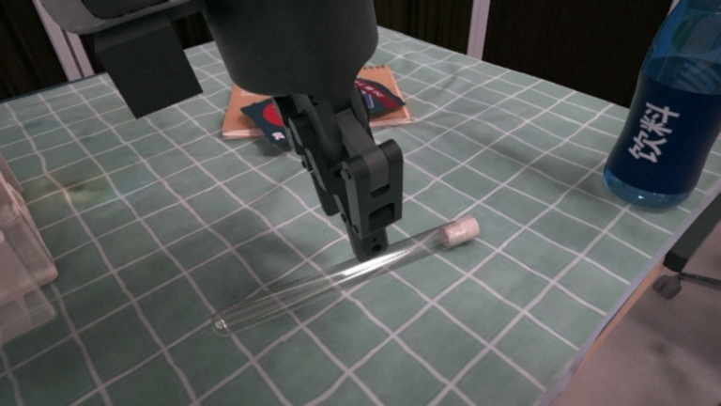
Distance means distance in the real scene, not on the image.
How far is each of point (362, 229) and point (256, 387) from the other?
0.420 feet

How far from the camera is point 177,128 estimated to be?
53.6 centimetres

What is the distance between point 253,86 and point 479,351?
212 millimetres

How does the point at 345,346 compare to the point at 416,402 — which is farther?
the point at 345,346

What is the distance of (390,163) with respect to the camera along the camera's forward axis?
19.6 centimetres

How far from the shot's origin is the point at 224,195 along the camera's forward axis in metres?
0.430

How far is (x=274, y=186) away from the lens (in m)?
0.434

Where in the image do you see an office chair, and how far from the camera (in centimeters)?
(661, 287), 122.9 centimeters

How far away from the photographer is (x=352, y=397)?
10.59 inches

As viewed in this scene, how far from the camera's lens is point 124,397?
0.899 ft

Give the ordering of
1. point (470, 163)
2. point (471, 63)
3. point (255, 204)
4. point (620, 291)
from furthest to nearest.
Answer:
point (471, 63)
point (470, 163)
point (255, 204)
point (620, 291)

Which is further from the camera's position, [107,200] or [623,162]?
[107,200]

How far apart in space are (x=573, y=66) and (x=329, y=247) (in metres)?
1.253

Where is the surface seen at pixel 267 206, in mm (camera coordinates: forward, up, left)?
(410, -3, 85)

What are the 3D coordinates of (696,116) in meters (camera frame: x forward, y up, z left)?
(0.334, 0.064, -0.248)

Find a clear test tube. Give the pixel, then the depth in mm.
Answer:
(416, 248), 341 mm

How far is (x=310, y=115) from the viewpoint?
21.9 cm

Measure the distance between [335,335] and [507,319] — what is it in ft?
0.387

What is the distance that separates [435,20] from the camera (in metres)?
1.182
